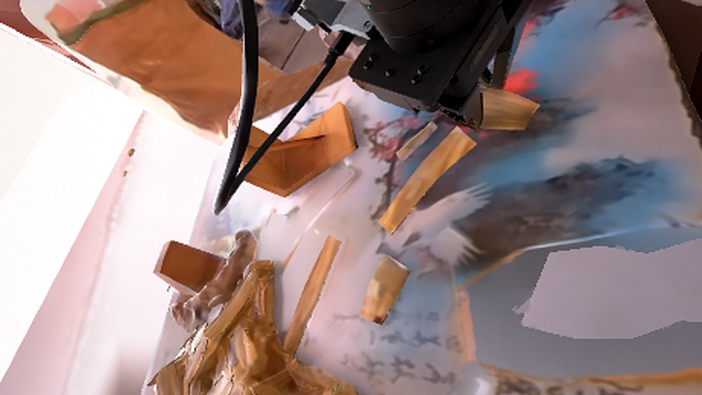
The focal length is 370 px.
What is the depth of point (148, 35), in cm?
98.7
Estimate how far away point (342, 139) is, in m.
0.386
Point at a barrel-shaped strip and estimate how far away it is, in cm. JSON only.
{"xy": [499, 105], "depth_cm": 27.0}
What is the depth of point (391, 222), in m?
0.312
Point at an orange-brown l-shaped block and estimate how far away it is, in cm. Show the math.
Location: (300, 151)
Opposite edges: (255, 186), (350, 121)
Size in pixels = sqrt((350 - 255)^2 + (186 - 121)^2) = 115 px
Actual size: about 12.4 cm
Distance from the camera = focal length * actual size / size in pixels = 370 * 12.4 / 115 = 39.9 cm
